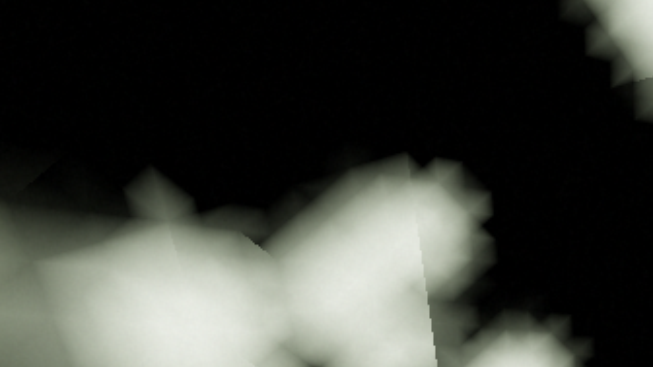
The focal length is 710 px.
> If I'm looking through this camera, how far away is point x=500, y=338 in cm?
75.4 centimeters.
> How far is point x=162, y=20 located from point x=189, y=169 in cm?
12.3 centimeters.
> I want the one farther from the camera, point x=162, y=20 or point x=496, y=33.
Point x=496, y=33.
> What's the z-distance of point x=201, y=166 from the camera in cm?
58.6 centimeters.
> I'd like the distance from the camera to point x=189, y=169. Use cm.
58.4 centimeters.
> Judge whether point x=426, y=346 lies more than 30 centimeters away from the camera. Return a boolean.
True
